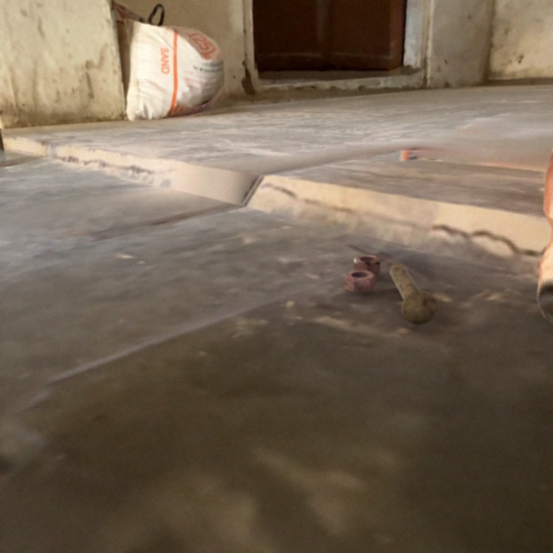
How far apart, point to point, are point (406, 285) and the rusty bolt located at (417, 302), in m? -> Around 0.025 meters.
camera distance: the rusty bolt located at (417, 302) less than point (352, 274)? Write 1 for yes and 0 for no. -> 1
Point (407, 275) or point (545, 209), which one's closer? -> Point (545, 209) is closer to the camera.
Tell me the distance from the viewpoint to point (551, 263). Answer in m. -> It's 0.268 meters away.
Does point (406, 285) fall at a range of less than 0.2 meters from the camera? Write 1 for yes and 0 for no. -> 0
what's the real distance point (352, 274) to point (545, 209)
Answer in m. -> Best guess: 0.109 meters.
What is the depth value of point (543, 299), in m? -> That's 0.276 meters.
